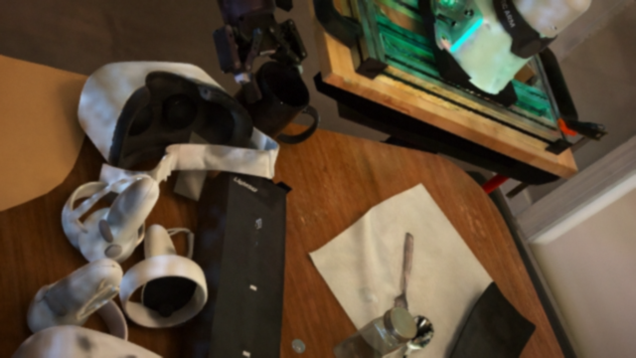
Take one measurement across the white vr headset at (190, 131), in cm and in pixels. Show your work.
Actual size ≈ 24.5 cm
Endpoints: (78, 110), (279, 149)
Size in pixels = √((279 - 78)² + (149 - 110)²) = 205 px
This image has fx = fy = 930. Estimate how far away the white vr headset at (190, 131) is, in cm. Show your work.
Depth = focal length × actual size / size in pixels = 930 × 24.5 / 205 = 111.1 cm
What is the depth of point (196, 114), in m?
1.165
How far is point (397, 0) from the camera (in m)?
1.671
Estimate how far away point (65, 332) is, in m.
0.835
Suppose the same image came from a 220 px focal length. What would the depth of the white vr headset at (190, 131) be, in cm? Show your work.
Depth = focal length × actual size / size in pixels = 220 × 24.5 / 205 = 26.3 cm
